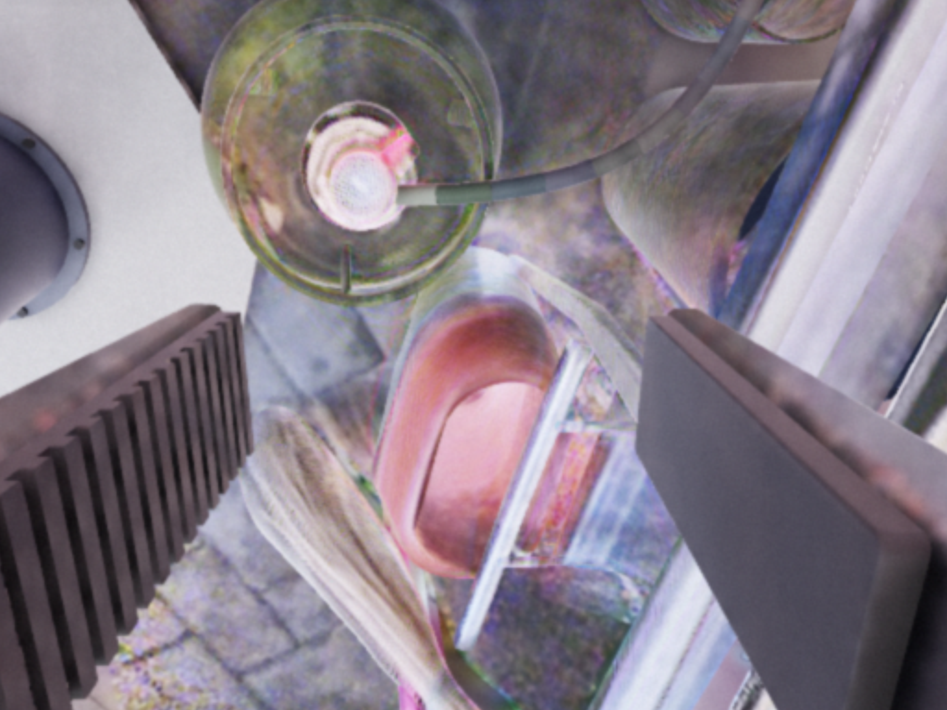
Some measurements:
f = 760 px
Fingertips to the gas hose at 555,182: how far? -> about 0.441 metres
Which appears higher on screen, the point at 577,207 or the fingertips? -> the point at 577,207
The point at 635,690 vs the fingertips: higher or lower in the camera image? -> lower
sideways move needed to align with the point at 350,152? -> 0.073 metres left
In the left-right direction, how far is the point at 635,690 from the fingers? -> 0.072 metres right
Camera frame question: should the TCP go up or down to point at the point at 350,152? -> up
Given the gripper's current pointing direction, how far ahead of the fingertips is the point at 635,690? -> about 0.144 metres
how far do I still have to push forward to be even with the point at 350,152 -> about 0.435 metres
